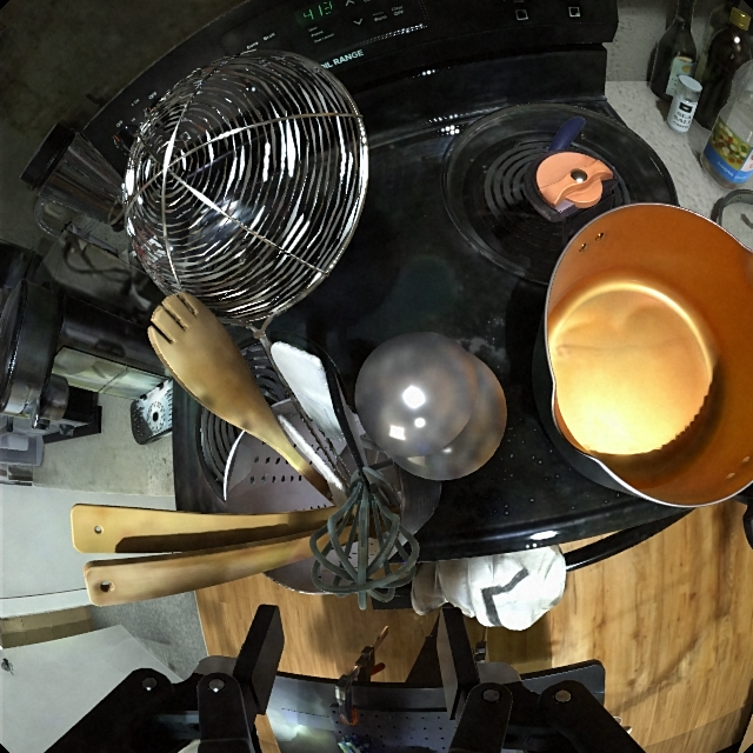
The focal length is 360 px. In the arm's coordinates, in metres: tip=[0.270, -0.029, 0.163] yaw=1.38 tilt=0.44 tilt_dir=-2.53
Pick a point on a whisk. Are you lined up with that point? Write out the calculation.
Whisk: at (364, 585)
Where the gripper would land: (450, 518)
Offset right in the image ≈ -0.005 m
Offset up in the image ≈ 0.007 m, after correcting for the viewing angle (in raw pixels, the point is below the landing spot)
Image right, in the arm's axes = (cos(yaw), sin(yaw)) = (cos(1.38), sin(1.38)) = (0.190, 0.982)
Image up, in the arm's axes = (-sin(yaw), cos(yaw)) = (-0.982, 0.190)
Move = offset right * image right + offset up * image up = -0.005 * (0.190, 0.982) + 0.007 * (-0.982, 0.190) = (-0.008, -0.004) m
Target = tip + move = (0.270, -0.029) + (-0.008, -0.004) = (0.262, -0.033) m
Length of the move = sqrt((-0.008)^2 + (-0.004)^2) = 0.009 m
Lined up (within 0.02 m)? 0.009 < 0.02, so yes
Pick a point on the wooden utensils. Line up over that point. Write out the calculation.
Wooden utensils: at (215, 566)
Where the gripper would land: (450, 518)
Offset right in the image ≈ -0.096 m
Offset up in the image ≈ -0.001 m
Image right, in the arm's axes = (cos(yaw), sin(yaw)) = (cos(1.38), sin(1.38)) = (0.190, 0.982)
Image up, in the arm's axes = (-sin(yaw), cos(yaw)) = (-0.982, 0.190)
Move = offset right * image right + offset up * image up = -0.096 * (0.190, 0.982) + (-0.001) * (-0.982, 0.190) = (-0.017, -0.094) m
Target = tip + move = (0.270, -0.029) + (-0.017, -0.094) = (0.253, -0.123) m
Length of the move = sqrt((-0.017)^2 + (-0.094)^2) = 0.096 m
Lined up to begin with (within 0.02 m)? 0.096 >= 0.02, so no
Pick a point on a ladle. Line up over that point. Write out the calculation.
Ladle: at (404, 382)
Where the gripper would land: (450, 518)
Offset right in the image ≈ 0.013 m, after correcting for the viewing angle (in raw pixels, the point is left of the landing spot)
Offset up in the image ≈ 0.093 m
Image right, in the arm's axes = (cos(yaw), sin(yaw)) = (cos(1.38), sin(1.38)) = (0.190, 0.982)
Image up, in the arm's axes = (-sin(yaw), cos(yaw)) = (-0.982, 0.190)
Move = offset right * image right + offset up * image up = 0.013 * (0.190, 0.982) + 0.093 * (-0.982, 0.190) = (-0.089, 0.030) m
Target = tip + move = (0.270, -0.029) + (-0.089, 0.030) = (0.181, 0.001) m
Length of the move = sqrt((-0.089)^2 + 0.030^2) = 0.094 m
Lined up to begin with (within 0.02 m)? 0.094 >= 0.02, so no
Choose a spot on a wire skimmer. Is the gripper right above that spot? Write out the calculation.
Wire skimmer: at (307, 290)
Where the gripper would land: (450, 518)
Offset right in the image ≈ -0.034 m
Offset up in the image ≈ 0.142 m
Image right, in the arm's axes = (cos(yaw), sin(yaw)) = (cos(1.38), sin(1.38)) = (0.190, 0.982)
Image up, in the arm's axes = (-sin(yaw), cos(yaw)) = (-0.982, 0.190)
Move = offset right * image right + offset up * image up = -0.034 * (0.190, 0.982) + 0.142 * (-0.982, 0.190) = (-0.146, -0.006) m
Target = tip + move = (0.270, -0.029) + (-0.146, -0.006) = (0.124, -0.035) m
Length of the move = sqrt((-0.146)^2 + (-0.006)^2) = 0.146 m
Lined up (within 0.02 m)? 0.146 >= 0.02, so no
